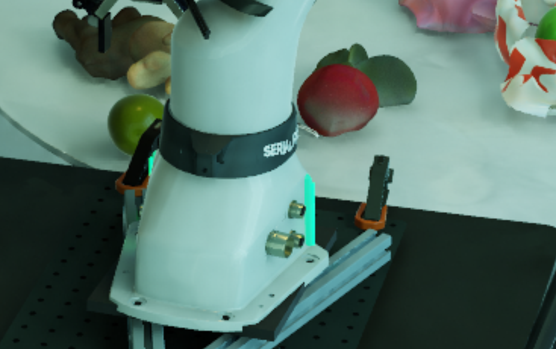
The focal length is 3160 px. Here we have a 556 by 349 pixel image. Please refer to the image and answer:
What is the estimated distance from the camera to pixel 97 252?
2.933m

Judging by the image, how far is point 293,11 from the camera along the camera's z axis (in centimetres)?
272.7

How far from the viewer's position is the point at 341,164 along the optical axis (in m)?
3.235

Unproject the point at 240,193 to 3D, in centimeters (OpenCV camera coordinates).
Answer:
(-3.3, 1.7, 276.0)

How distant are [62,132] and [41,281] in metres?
0.425

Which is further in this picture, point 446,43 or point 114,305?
point 446,43

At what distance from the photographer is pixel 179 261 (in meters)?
2.741

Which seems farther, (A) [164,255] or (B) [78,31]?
(B) [78,31]

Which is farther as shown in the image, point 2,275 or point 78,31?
point 78,31

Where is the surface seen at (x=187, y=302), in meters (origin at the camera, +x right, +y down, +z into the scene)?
(-0.079, 0.111, 2.749)

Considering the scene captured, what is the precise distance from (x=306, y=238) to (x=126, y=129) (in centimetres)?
39.7

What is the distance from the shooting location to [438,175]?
3219 millimetres

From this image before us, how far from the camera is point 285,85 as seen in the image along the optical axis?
277.0cm

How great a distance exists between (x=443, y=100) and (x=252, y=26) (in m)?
0.688

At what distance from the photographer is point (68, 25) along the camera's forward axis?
3423 millimetres

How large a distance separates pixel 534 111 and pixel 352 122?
0.192m

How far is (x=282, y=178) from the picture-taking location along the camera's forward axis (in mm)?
2794

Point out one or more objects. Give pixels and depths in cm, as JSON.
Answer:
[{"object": "red radish", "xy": [349, 106], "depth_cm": 326.2}]
